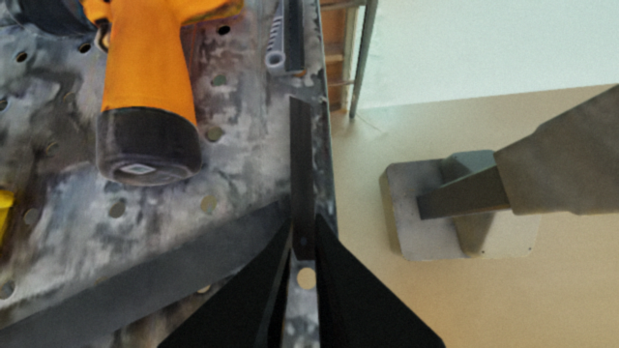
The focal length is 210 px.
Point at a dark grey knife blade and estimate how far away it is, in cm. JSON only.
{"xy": [297, 151], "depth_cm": 12.7}
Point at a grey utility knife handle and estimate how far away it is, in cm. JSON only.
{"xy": [291, 12], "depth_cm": 17.7}
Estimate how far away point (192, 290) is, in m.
0.12
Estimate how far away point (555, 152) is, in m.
0.39
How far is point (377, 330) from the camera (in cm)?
4.2
